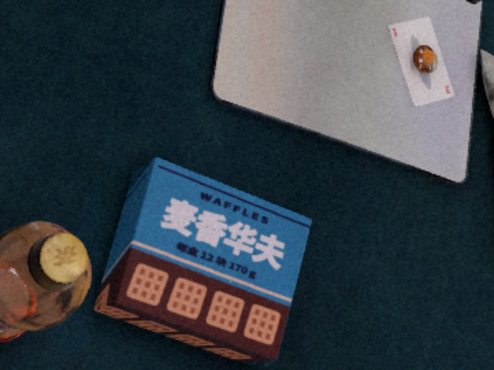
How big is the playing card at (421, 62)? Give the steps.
True size ~ 8.7 cm
Opposite edges: (408, 20), (434, 101)
Size in the image = sqrt((434 - 408)**2 + (101 - 20)**2) = 85 px
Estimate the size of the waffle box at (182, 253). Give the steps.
True size ~ 16.6 cm
Opposite edges: (116, 230), (294, 293)
Size in the image = sqrt((294 - 116)**2 + (293 - 230)**2) = 189 px
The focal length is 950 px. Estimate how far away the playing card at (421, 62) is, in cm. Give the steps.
Depth = focal length * true size / size in the image = 950 * 8.7 / 85 = 97.2 cm
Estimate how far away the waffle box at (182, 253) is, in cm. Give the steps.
Depth = focal length * true size / size in the image = 950 * 16.6 / 189 = 83.4 cm
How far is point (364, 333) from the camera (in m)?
0.927
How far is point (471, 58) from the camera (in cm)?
101.5
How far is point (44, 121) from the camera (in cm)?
82.2
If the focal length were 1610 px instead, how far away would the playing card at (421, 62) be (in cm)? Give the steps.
Depth = focal length * true size / size in the image = 1610 * 8.7 / 85 = 164.8 cm
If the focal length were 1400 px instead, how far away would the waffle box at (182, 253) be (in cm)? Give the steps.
Depth = focal length * true size / size in the image = 1400 * 16.6 / 189 = 123.0 cm
